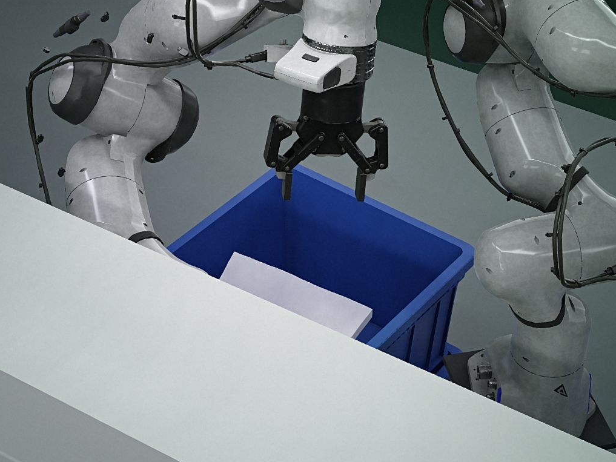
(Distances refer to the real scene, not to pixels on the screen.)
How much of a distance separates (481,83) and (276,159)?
436mm

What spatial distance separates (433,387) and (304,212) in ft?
5.340

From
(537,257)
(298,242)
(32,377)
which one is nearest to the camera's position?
(32,377)

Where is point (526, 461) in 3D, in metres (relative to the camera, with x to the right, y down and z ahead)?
(0.208, 0.218, 1.354)

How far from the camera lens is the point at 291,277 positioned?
2736 mm

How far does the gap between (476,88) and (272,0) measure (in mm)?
476

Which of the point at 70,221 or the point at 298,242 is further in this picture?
the point at 298,242

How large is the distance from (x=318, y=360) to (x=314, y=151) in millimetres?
366

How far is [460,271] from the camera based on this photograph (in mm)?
2761

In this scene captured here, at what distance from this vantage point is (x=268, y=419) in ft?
4.562

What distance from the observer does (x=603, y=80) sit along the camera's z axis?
5.974 ft

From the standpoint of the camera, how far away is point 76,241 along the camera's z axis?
5.240 feet

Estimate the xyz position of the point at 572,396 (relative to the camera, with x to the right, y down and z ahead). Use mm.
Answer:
(388, 243, 2091)

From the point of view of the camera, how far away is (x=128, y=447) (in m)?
0.630

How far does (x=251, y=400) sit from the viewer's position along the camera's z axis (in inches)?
55.53

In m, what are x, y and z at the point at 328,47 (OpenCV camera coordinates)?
(0.024, -0.212, 1.649)

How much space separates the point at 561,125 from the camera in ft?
6.574

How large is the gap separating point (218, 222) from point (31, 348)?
55.88 inches

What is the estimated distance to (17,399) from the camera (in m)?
0.651

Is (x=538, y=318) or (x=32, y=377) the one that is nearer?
(x=32, y=377)

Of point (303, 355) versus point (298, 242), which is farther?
point (298, 242)

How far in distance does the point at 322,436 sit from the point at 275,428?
0.153 ft

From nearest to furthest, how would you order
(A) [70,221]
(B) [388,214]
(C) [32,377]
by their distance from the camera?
(C) [32,377] → (A) [70,221] → (B) [388,214]
